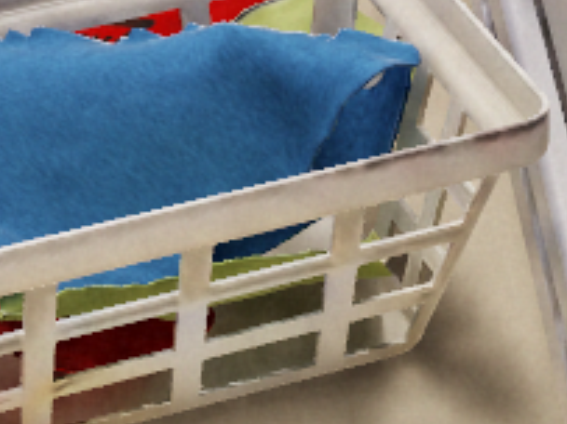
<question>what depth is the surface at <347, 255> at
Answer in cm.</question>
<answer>69.9 centimeters.</answer>
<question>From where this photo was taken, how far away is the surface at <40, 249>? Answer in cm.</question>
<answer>65.8 centimeters.</answer>
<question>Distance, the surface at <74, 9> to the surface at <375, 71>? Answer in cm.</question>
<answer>6.8 centimeters.</answer>
